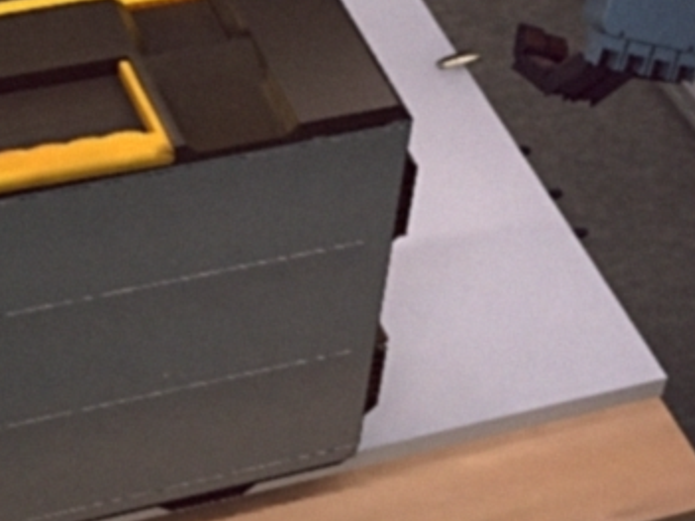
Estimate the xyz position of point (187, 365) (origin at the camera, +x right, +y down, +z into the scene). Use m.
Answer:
(-0.095, 0.063, 1.392)

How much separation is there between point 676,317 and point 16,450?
50.24 inches

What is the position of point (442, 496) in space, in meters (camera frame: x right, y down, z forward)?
(0.062, 0.155, 1.544)

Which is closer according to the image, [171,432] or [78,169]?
[78,169]

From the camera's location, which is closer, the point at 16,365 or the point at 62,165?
the point at 62,165

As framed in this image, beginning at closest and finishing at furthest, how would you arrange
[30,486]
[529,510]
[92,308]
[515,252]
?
[92,308] → [30,486] → [529,510] → [515,252]

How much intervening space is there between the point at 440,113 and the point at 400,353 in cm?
25.6

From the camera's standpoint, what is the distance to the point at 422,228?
1696mm

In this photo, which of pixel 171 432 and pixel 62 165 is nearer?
pixel 62 165

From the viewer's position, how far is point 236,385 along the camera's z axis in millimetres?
1422

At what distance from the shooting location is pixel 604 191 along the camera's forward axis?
2671mm

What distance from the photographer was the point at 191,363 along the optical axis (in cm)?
139.2

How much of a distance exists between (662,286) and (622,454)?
100.1 cm

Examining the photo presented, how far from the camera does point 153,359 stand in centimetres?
137.6

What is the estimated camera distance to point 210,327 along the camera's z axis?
1376mm

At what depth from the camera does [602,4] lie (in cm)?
175.0

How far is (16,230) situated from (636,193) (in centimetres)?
150.4

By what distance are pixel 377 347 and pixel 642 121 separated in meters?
1.37

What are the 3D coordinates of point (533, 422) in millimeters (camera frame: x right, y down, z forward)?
(126, 110, 1594)

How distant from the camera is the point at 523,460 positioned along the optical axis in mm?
1574

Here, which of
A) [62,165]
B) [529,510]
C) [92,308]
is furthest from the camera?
[529,510]

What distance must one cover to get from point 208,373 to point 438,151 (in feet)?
1.35

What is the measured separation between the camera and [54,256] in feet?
4.21
